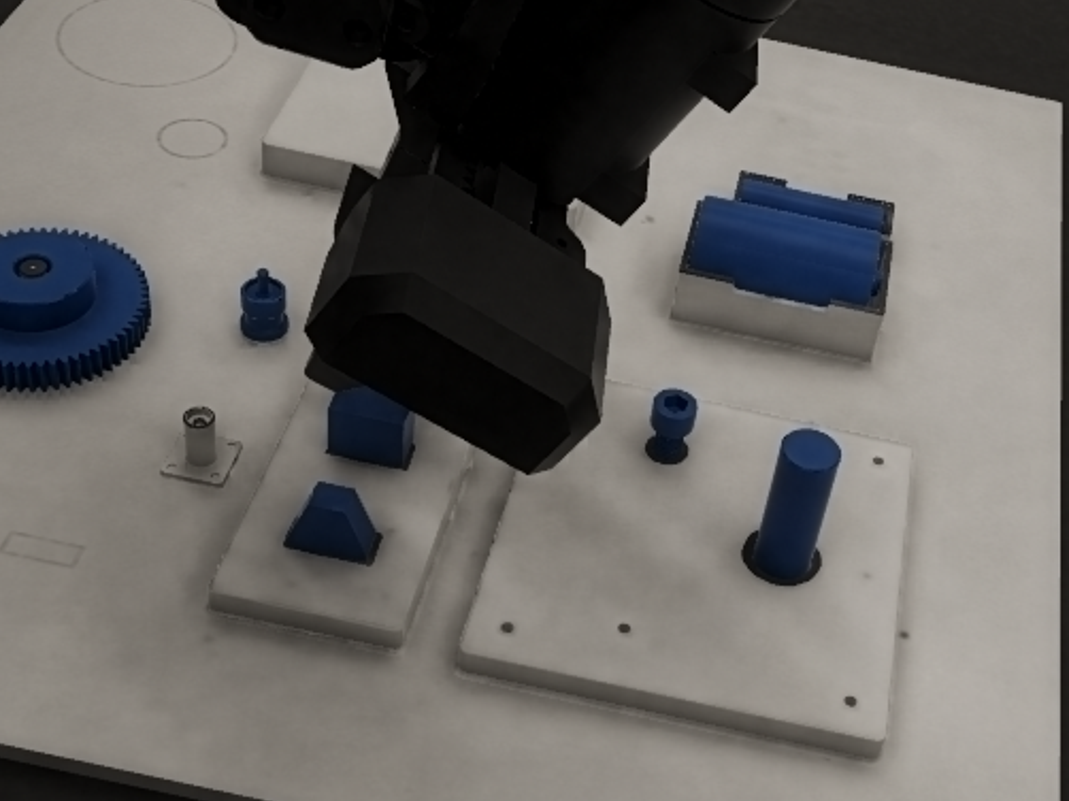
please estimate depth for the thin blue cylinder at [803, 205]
about 23.4 inches
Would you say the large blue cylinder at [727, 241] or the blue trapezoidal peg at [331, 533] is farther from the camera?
the large blue cylinder
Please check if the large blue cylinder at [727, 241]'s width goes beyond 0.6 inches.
yes
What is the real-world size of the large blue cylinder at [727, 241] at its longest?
about 2.4 inches
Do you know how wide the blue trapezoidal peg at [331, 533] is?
about 0.8 inches
